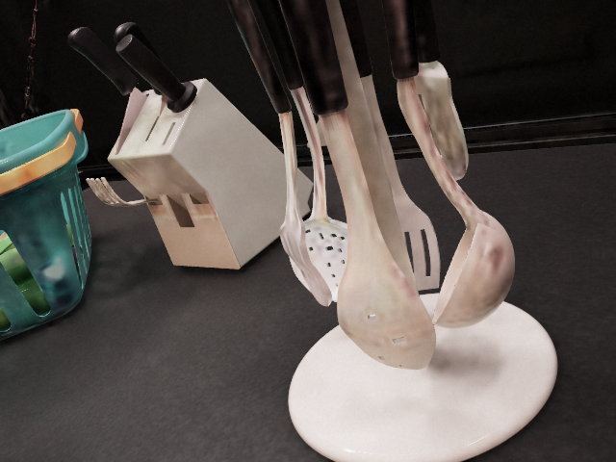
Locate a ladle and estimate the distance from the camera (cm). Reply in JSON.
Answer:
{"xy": [467, 290], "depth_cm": 22.9}

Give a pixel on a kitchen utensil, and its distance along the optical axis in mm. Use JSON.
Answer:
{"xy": [246, 28], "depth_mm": 231}

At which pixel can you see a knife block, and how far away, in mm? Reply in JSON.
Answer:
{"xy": [205, 192], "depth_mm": 428}

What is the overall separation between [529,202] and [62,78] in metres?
0.676

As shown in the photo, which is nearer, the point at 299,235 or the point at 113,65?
the point at 299,235

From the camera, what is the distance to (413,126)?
230 millimetres

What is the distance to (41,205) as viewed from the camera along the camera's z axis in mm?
436

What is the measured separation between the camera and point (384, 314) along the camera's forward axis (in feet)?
0.768

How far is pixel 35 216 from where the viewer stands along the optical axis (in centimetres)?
43.3

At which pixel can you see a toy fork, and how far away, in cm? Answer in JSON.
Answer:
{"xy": [106, 196], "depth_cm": 44.1}

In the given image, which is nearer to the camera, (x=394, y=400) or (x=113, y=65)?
(x=394, y=400)

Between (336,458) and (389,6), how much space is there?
17.3 cm

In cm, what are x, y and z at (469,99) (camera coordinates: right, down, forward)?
(13.9, -11.3, 54.2)

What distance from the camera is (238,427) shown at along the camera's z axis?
295mm

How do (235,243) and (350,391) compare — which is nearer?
(350,391)

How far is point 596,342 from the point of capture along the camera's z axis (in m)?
0.275

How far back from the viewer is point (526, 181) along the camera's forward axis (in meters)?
0.452

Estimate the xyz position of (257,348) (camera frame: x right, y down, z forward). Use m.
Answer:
(-0.028, 0.066, 0.353)

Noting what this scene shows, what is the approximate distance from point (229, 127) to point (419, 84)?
8.45 inches

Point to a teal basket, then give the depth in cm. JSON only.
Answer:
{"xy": [31, 157], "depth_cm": 41.4}

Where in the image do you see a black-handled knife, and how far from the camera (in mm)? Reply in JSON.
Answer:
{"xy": [89, 47], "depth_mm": 430}

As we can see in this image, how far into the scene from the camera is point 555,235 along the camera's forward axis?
369 mm

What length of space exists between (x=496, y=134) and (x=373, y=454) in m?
0.345
